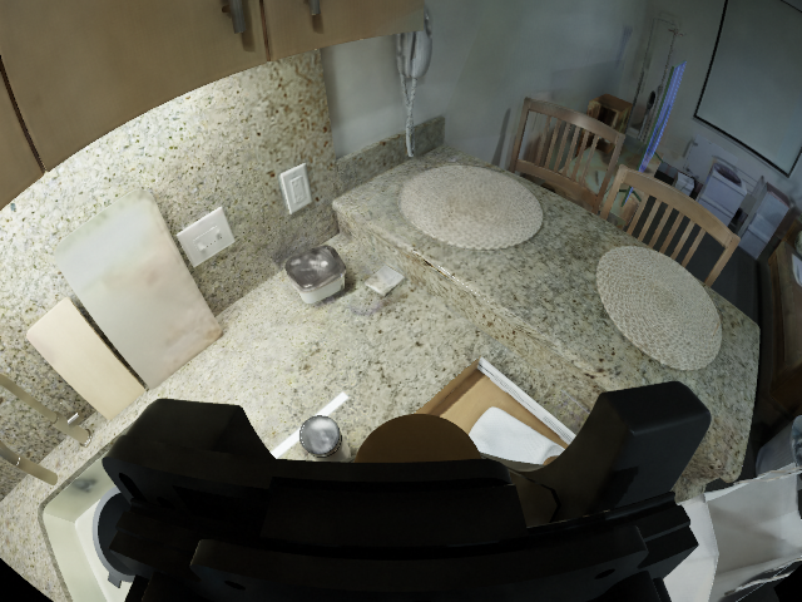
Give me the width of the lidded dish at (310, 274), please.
133mm
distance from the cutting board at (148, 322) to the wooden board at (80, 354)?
179mm
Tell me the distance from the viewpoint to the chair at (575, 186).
1402mm
